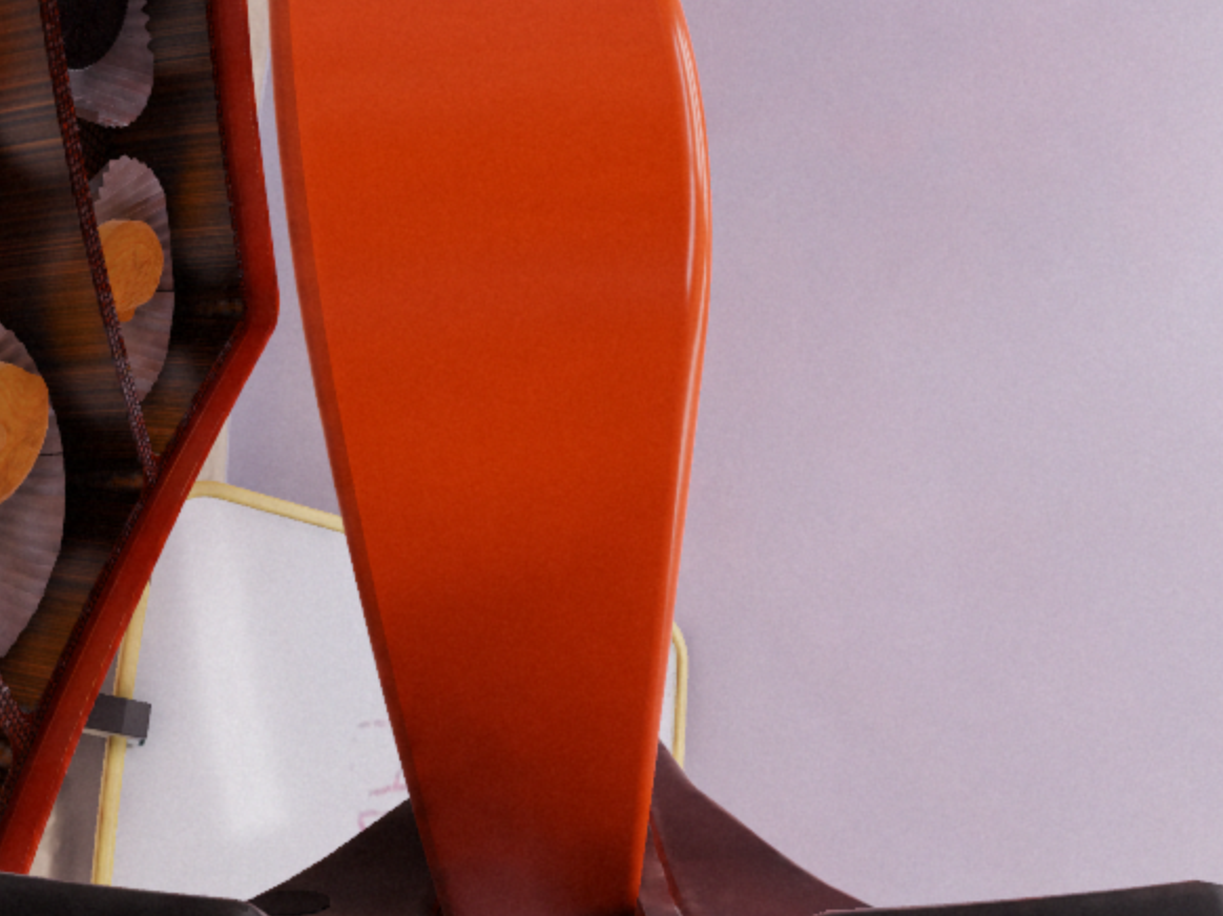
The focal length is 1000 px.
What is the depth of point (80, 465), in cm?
28.5
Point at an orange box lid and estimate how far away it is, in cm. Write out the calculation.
Pixel: (528, 513)
Opposite edges: (332, 471), (695, 431)
Size in the image = √((695 - 332)² + (471 - 431)²) = 365 px
True size ≈ 1.6 cm
Distance from the camera = focal length · true size / size in the image = 1000 · 1.6 / 365 = 4.4 cm
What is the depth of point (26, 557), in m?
0.259
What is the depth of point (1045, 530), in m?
0.539
